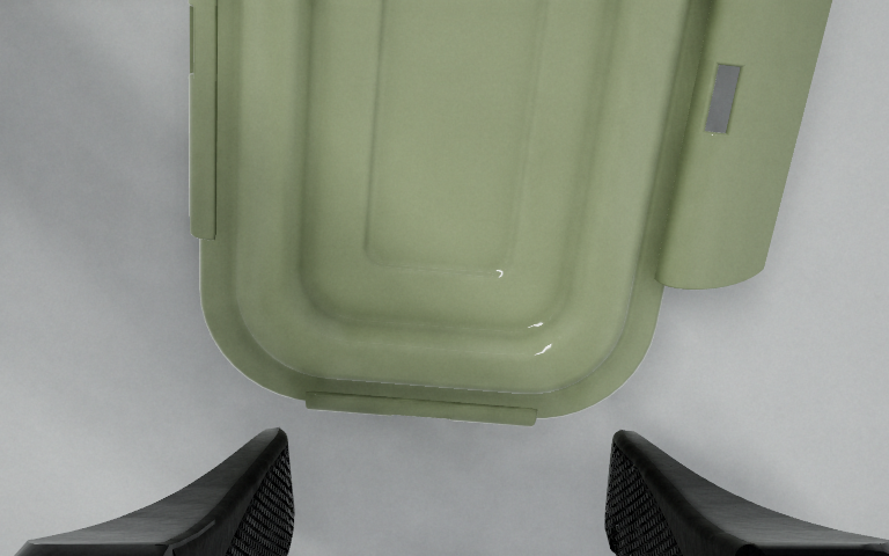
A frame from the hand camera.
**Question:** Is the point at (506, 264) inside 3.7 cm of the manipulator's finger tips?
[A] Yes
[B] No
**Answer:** B

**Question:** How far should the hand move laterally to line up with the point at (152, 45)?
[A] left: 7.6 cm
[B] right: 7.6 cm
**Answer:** A

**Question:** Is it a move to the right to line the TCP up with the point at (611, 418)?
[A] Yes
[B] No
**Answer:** A

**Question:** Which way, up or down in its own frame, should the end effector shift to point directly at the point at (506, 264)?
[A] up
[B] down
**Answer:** A

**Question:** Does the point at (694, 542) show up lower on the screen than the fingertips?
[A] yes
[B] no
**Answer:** A

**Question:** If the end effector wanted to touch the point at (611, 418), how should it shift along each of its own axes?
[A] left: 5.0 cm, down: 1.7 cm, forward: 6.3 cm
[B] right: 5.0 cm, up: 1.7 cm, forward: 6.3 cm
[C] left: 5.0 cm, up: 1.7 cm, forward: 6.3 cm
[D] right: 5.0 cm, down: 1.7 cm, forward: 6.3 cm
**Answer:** D

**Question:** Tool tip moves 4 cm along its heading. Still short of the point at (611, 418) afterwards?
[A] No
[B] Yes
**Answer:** B

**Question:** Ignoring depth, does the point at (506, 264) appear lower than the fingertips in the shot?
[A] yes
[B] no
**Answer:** B

